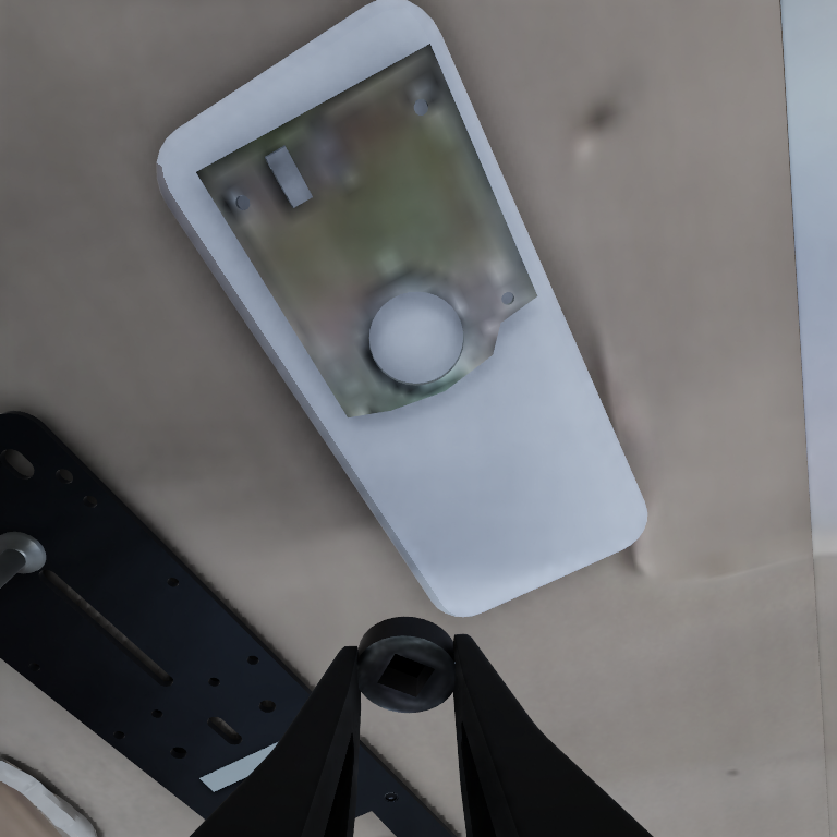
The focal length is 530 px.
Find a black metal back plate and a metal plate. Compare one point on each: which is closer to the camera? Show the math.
Black metal back plate: pixel (59, 537), depth ~ 15.9 cm
Metal plate: pixel (419, 217), depth ~ 10.6 cm
Comparison: 10.6 < 15.9
Answer: metal plate
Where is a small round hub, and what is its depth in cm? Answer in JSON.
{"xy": [422, 679], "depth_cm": 10.5}
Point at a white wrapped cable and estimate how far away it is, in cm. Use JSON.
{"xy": [21, 781], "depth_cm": 19.6}
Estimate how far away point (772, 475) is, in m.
0.165
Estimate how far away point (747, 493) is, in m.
0.167
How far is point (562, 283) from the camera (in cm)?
14.1
